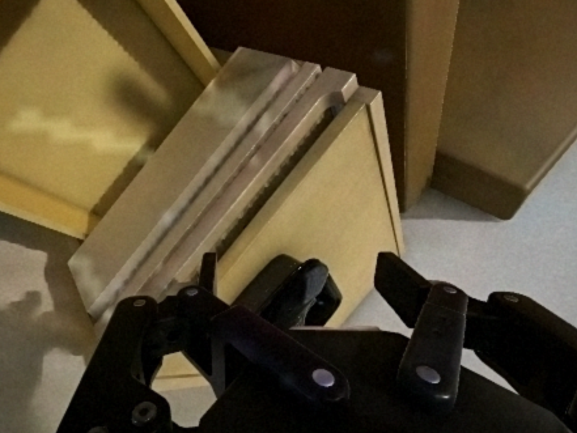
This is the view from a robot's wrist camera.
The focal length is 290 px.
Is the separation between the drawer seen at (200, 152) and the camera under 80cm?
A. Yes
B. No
A
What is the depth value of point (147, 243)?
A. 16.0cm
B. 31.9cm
B
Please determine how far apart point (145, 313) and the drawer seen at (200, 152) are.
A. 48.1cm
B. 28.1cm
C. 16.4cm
B
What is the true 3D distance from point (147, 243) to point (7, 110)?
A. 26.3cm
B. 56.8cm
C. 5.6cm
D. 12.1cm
A
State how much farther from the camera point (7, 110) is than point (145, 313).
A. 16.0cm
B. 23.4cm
B
